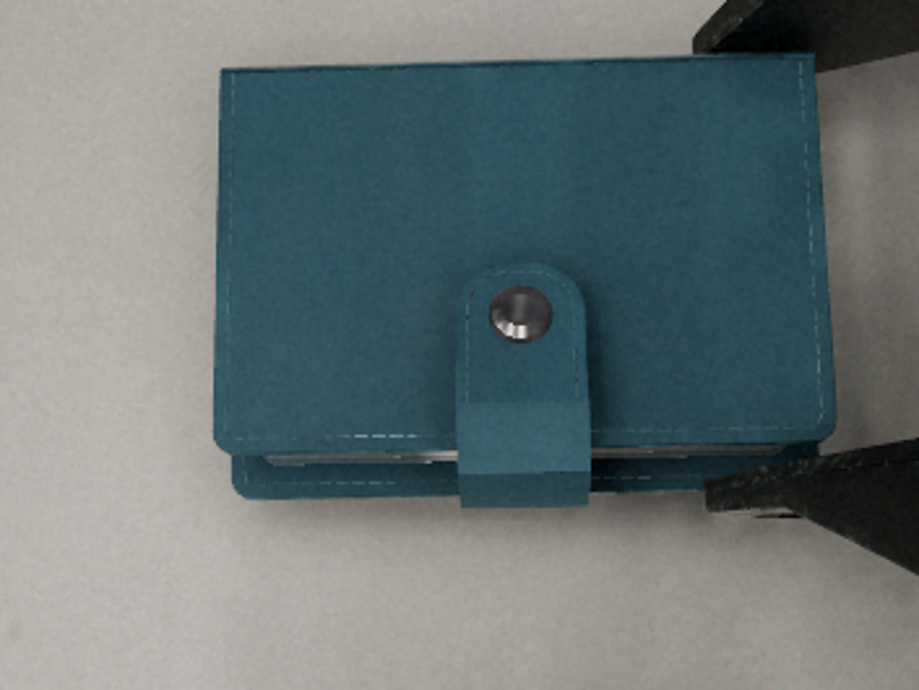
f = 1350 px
Not the length, the width: how wide is the teal card holder (mm)? Answer: approximately 106 mm
Estimate the distance from the camera to the teal card holder. Report lengths in mm. Answer: approximately 235 mm
